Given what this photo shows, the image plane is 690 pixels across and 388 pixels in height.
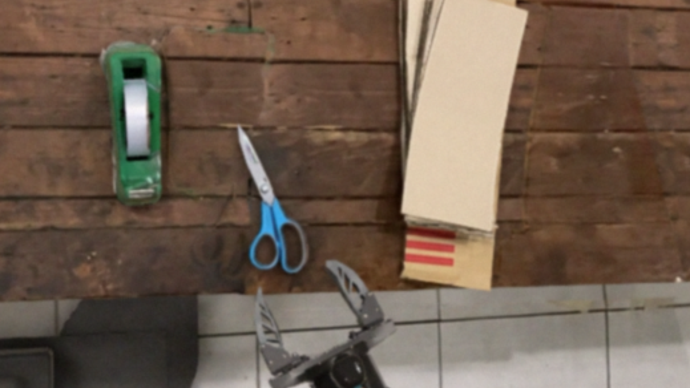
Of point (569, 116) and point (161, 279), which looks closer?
point (161, 279)

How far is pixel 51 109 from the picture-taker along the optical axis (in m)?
1.343

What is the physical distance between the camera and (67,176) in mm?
1348

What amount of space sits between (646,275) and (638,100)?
263 mm

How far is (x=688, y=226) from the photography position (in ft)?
5.141

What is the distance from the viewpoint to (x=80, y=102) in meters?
1.352

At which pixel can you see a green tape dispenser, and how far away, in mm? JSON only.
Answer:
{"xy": [128, 65], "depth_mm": 1328}

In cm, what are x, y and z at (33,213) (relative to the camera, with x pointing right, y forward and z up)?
(-40.3, 133.7, -2.5)

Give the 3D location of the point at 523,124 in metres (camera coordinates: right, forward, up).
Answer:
(0.261, 1.504, 0.102)

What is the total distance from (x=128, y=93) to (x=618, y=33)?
0.746 meters

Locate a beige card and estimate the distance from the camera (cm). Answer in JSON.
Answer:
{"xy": [471, 140], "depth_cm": 142.4}

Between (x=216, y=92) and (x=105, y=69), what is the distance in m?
0.150

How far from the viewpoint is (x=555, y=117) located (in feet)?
4.977

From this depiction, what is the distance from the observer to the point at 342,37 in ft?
4.724

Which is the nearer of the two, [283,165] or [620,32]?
[283,165]

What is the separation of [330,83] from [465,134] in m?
0.202

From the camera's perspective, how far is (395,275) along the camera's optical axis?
1455mm

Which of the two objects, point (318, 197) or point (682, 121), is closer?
point (318, 197)

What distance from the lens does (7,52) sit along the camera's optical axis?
1.330m
